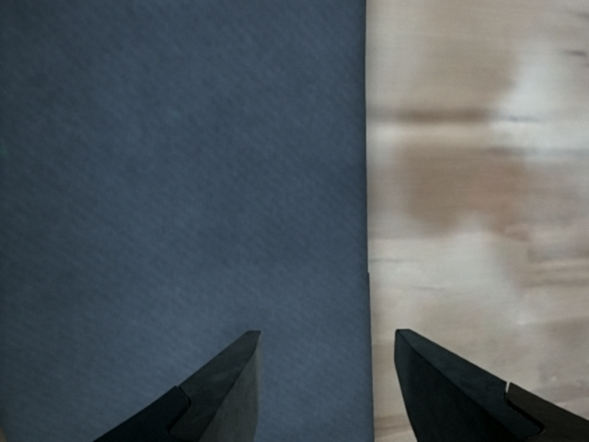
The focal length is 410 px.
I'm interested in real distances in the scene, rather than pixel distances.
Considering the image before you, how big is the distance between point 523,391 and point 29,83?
0.140 m

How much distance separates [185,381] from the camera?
76 millimetres

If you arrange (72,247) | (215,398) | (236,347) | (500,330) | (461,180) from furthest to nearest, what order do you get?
(500,330) > (461,180) > (72,247) > (236,347) > (215,398)

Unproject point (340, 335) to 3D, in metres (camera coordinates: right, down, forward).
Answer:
(0.017, 0.044, 0.158)

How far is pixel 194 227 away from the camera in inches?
5.36

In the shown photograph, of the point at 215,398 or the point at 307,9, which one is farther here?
the point at 307,9

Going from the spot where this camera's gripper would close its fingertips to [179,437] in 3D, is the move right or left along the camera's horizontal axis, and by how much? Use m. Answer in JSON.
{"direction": "left", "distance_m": 0.025}

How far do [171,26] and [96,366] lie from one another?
11.1cm

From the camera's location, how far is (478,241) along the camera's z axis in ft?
0.558

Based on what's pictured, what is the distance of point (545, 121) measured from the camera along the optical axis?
0.165 m

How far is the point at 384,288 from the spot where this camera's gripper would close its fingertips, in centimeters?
6.2

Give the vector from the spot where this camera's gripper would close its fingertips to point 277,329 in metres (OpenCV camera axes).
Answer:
(-0.015, 0.006, 0.042)

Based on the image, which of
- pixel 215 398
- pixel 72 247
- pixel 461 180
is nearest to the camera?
pixel 215 398

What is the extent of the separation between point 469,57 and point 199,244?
0.389 ft

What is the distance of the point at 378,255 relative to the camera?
0.526 ft

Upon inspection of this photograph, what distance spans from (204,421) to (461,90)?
0.142 metres

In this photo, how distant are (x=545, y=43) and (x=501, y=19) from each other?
2.2 cm

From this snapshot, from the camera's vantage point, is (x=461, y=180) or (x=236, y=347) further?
(x=461, y=180)

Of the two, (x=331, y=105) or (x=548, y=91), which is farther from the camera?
(x=548, y=91)

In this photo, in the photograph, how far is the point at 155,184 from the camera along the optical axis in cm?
13.0

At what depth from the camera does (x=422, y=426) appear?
0.288ft

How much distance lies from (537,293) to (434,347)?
120 mm

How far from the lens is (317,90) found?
136 mm

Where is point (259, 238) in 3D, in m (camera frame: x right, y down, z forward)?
(-0.012, 0.006, 0.142)

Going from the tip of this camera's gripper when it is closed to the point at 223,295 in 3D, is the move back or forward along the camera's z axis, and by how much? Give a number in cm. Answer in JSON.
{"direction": "forward", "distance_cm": 3.4}

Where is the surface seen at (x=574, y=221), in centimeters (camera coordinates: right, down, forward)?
(12.2, 0.0, 18.0)

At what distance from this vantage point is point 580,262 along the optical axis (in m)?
0.186
